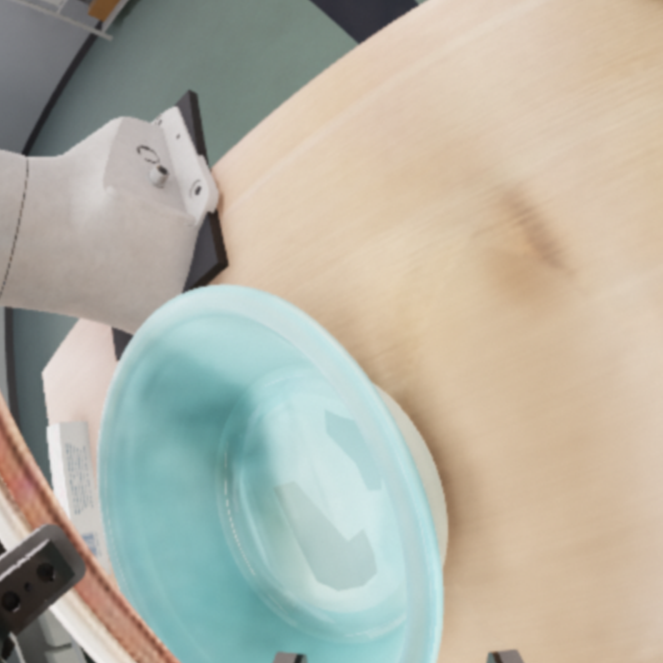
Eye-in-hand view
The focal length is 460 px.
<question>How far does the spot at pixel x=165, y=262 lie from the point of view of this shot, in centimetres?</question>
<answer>32.8 centimetres</answer>
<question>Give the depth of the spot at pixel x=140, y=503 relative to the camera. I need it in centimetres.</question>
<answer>26.9 centimetres</answer>
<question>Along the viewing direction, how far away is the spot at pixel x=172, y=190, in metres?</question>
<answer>0.343 metres</answer>
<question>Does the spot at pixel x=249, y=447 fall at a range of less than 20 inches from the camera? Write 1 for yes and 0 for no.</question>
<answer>1</answer>
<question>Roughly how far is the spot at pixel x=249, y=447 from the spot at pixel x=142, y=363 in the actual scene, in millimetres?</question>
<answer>95 millimetres</answer>
